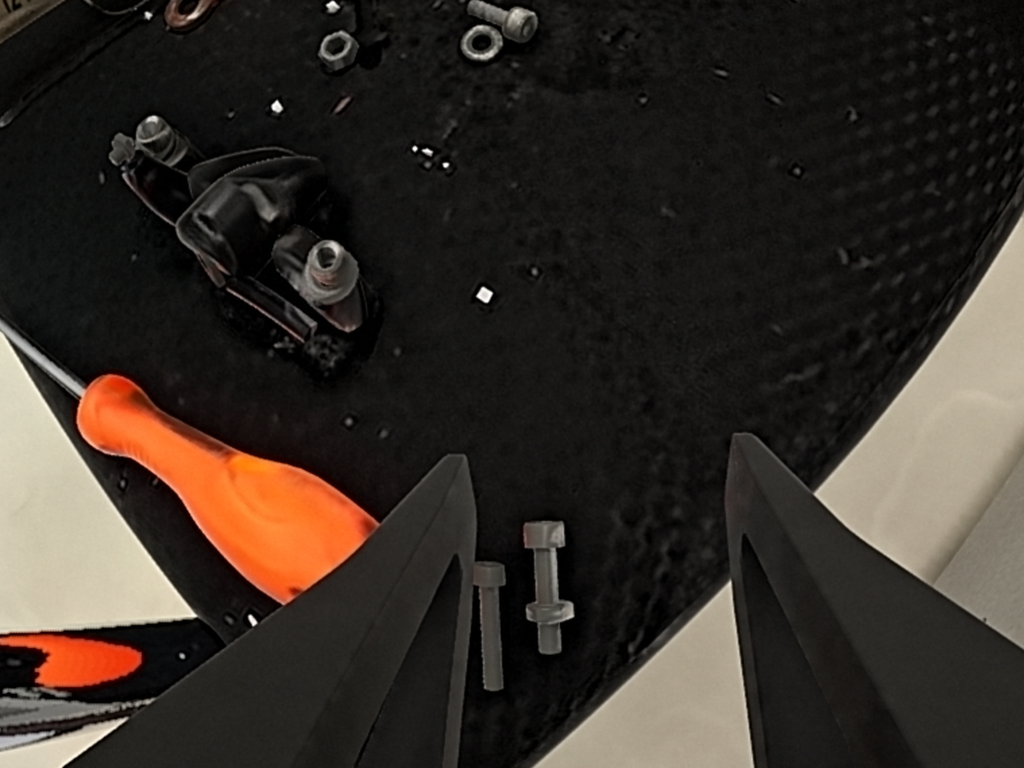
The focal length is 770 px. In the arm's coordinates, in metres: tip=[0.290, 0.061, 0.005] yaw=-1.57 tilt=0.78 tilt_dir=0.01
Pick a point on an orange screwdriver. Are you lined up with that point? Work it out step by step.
Orange screwdriver: pixel (293, 513)
Going straight down, the gripper lands at: (605, 476)
Error right in the image ~ -0.073 m
Error up in the image ~ -0.010 m
Image right, in the arm's axes = (cos(yaw), sin(yaw)) = (cos(-1.57), sin(-1.57)) = (0.001, -1.000)
Image up, in the arm's axes = (-sin(yaw), cos(yaw)) = (1.000, 0.001)
Move = error right * image right + error up * image up = -0.073 * (0.001, -1.000) + (-0.010) * (1.000, 0.001) = (-0.010, 0.073) m
Target = tip + move = (0.290, 0.061) + (-0.010, 0.073) = (0.280, 0.134) m
Length of the move = sqrt((-0.010)**2 + 0.073**2) = 0.074 m
Lined up (within 0.02 m)? 0.074 >= 0.02, so no
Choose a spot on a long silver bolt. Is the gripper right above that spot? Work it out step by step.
Long silver bolt: pixel (549, 535)
Going straight down, the gripper lands at: (605, 476)
Error right in the image ~ -0.014 m
Error up in the image ~ -0.015 m
Image right, in the arm's axes = (cos(yaw), sin(yaw)) = (cos(-1.57), sin(-1.57)) = (0.001, -1.000)
Image up, in the arm's axes = (-sin(yaw), cos(yaw)) = (1.000, 0.001)
Move = error right * image right + error up * image up = -0.014 * (0.001, -1.000) + (-0.015) * (1.000, 0.001) = (-0.015, 0.014) m
Target = tip + move = (0.290, 0.061) + (-0.015, 0.014) = (0.275, 0.075) m
Length of the move = sqrt((-0.015)**2 + 0.014**2) = 0.021 m
Lined up (within 0.02 m)? 0.021 >= 0.02, so no
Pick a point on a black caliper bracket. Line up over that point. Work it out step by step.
Black caliper bracket: pixel (227, 223)
Going straight down, the gripper lands at: (605, 476)
Error right in the image ~ -0.091 m
Error up in the image ~ 0.058 m
Image right, in the arm's axes = (cos(yaw), sin(yaw)) = (cos(-1.57), sin(-1.57)) = (0.001, -1.000)
Image up, in the arm's axes = (-sin(yaw), cos(yaw)) = (1.000, 0.001)
Move = error right * image right + error up * image up = -0.091 * (0.001, -1.000) + 0.058 * (1.000, 0.001) = (0.058, 0.091) m
Target = tip + move = (0.290, 0.061) + (0.058, 0.091) = (0.348, 0.152) m
Length of the move = sqrt(0.058**2 + 0.091**2) = 0.108 m
Lined up already (within 0.02 m)? 0.108 >= 0.02, so no
